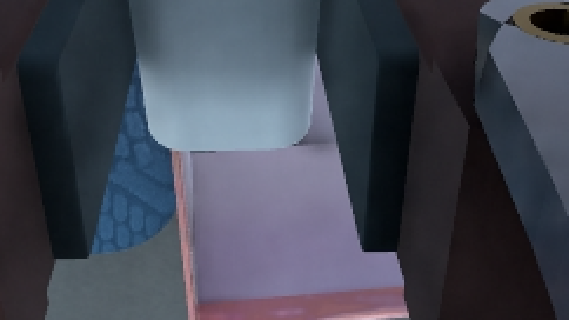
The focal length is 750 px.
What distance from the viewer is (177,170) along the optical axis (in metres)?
0.23

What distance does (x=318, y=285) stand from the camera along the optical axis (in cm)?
28.7

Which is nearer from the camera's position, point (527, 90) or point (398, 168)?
point (527, 90)

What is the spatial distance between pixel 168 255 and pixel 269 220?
172 mm

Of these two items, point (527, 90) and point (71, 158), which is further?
point (71, 158)

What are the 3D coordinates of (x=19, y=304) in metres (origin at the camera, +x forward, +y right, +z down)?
(0.054, -0.019, 0.010)

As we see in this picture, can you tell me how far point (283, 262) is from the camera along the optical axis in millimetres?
298

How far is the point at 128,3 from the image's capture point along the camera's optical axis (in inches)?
3.51

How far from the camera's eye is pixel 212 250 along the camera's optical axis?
304 mm

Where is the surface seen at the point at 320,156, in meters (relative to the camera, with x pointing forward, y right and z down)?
(0.360, 0.017, -0.002)

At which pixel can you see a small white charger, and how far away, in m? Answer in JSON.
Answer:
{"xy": [238, 43], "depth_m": 0.090}

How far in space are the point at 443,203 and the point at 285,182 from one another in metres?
0.29

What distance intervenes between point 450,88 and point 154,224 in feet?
1.17

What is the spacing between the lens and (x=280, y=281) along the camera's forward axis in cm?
28.9

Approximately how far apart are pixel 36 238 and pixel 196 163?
0.982 ft

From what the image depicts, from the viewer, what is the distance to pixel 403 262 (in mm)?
63

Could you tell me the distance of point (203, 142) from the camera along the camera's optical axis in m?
0.10
